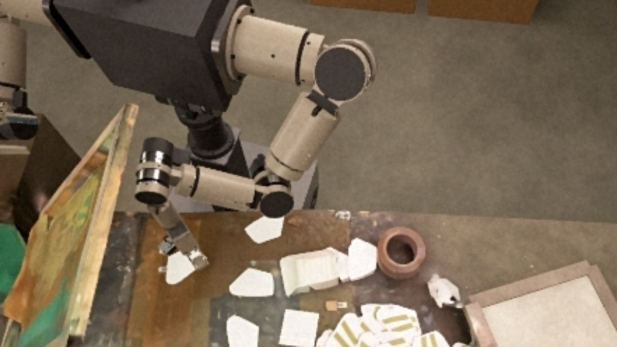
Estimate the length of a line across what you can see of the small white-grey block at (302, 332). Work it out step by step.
True size ≈ 8.1 cm
Opposite edges: (281, 329), (315, 334)
Size in the image = √((315 - 281)² + (334 - 329)²) = 34 px
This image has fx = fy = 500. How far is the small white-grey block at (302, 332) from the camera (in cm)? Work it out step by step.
Distance = focal length × true size / size in the image = 500 × 8.1 / 34 = 119.1 cm
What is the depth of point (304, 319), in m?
1.16
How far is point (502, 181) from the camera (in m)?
2.36
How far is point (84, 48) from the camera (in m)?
1.11
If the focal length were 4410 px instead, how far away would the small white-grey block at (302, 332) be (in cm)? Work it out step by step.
Distance = focal length × true size / size in the image = 4410 × 8.1 / 34 = 1050.6 cm
